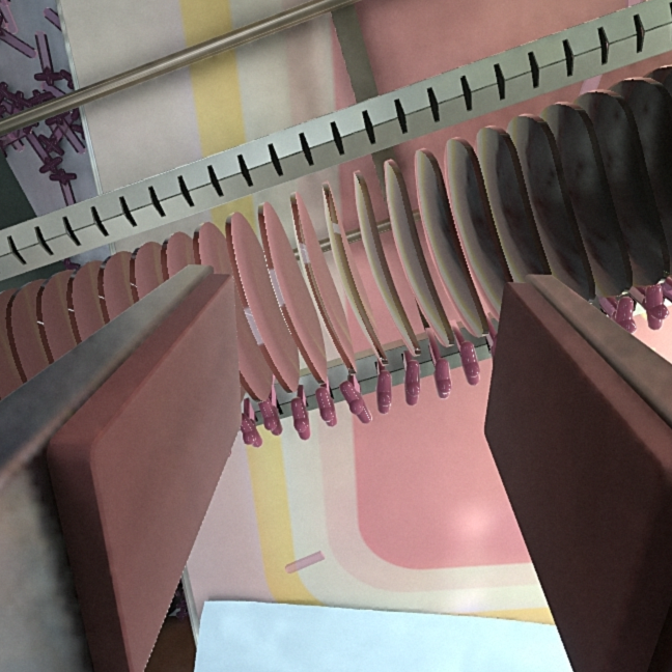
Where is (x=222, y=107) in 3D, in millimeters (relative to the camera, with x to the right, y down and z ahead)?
(-46, -93, 223)

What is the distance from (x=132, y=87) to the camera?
0.219 m

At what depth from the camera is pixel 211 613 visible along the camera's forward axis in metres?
0.328

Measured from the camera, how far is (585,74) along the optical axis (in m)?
0.166

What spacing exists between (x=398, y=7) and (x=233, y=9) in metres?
0.063

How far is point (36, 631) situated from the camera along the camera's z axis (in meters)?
0.034

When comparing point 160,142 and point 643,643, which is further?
point 160,142

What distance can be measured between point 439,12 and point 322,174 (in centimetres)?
7.6

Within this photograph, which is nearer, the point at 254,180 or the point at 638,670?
the point at 638,670

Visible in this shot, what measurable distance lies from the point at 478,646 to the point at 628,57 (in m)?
0.339

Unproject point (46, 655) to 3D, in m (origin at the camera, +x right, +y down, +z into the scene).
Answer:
(-0.019, 0.021, 0.036)

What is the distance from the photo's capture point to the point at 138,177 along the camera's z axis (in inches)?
9.17

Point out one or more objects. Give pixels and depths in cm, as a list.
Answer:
- thin round disc (445, 260): 16.3 cm

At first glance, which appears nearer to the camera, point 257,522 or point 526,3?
point 526,3

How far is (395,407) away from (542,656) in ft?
0.704

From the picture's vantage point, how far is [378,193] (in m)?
0.238

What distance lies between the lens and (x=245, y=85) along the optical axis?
22.0 cm

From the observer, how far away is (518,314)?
0.065 metres
